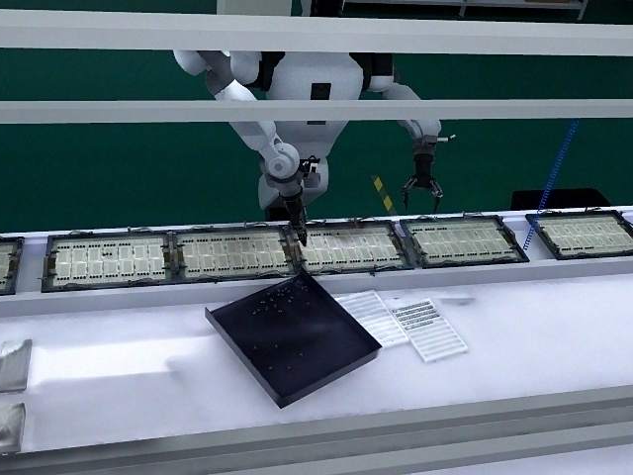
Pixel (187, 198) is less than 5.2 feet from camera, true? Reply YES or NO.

NO

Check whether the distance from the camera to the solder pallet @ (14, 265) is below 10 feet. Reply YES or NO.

YES

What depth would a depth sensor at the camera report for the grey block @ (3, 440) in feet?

4.9 feet

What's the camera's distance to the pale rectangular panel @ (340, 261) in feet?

6.8 feet

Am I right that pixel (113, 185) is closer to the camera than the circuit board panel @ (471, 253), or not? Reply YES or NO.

NO

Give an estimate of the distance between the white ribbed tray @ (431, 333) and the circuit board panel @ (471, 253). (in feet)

1.2 feet

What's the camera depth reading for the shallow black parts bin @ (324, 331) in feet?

6.0 feet

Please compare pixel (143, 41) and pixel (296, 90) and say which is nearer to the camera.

Pixel (143, 41)

